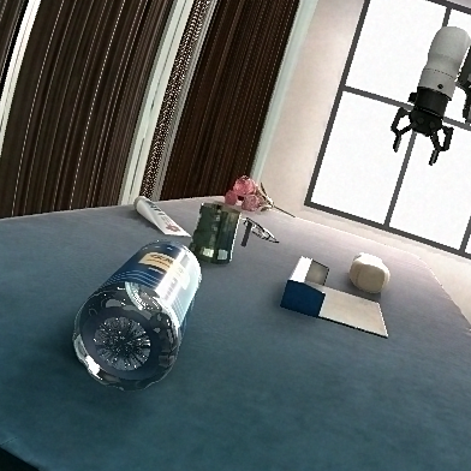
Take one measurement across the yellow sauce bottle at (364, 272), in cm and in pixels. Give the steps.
Physical size ≈ 6.9 cm
Edge pixels: (351, 268), (389, 281)
Size in pixels = √((389 − 351)² + (281 − 268)²) = 40 px
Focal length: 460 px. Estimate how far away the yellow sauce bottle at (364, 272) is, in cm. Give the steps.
Depth = focal length × physical size / size in pixels = 460 × 6.9 / 40 = 79.3 cm
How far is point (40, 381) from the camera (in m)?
0.253
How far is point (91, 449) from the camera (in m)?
0.214
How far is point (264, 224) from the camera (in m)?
1.190
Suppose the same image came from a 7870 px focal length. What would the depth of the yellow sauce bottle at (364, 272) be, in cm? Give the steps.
Depth = focal length × physical size / size in pixels = 7870 × 6.9 / 40 = 1357.6 cm
